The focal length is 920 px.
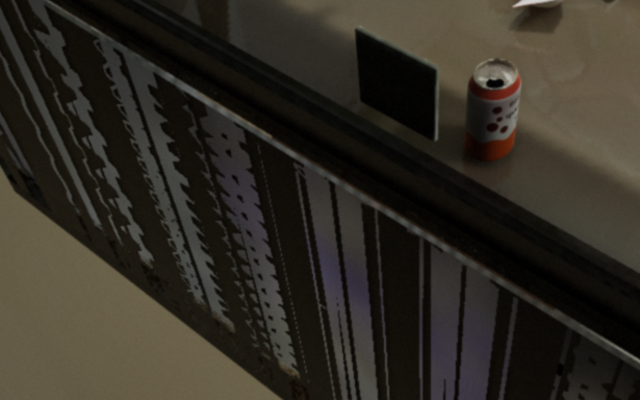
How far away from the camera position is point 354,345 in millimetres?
1524

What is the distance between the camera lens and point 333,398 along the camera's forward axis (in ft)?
5.781

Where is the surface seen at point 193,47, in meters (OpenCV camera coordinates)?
(-0.160, -0.192, 1.161)

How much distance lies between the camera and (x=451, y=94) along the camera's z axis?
1.190 m

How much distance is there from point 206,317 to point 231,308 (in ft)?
0.595

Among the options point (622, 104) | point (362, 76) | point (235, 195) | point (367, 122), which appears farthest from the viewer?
point (235, 195)

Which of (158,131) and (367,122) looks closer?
(367,122)

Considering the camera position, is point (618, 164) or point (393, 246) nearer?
point (618, 164)

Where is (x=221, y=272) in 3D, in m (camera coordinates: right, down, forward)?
(-0.183, 0.134, 1.718)

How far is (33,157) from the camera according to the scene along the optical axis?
6.839 ft

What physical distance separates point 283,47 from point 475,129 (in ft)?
1.083

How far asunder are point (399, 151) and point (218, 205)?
0.593 meters

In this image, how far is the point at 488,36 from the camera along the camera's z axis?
1.249 metres

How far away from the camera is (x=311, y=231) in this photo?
1316 mm

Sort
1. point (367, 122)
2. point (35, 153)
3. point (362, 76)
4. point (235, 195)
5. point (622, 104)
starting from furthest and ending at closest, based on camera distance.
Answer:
point (35, 153), point (235, 195), point (622, 104), point (367, 122), point (362, 76)

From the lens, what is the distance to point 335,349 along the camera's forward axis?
1598 millimetres

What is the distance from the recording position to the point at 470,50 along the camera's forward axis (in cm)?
123.6

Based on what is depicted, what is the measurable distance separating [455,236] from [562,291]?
0.134 m

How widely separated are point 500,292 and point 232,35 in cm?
52.4

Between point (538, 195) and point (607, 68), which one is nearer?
point (538, 195)

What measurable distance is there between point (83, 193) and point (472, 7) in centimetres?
107.2

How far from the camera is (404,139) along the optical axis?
1151mm

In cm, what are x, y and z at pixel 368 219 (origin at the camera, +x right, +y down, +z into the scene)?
(6.2, 2.4, 117.0)
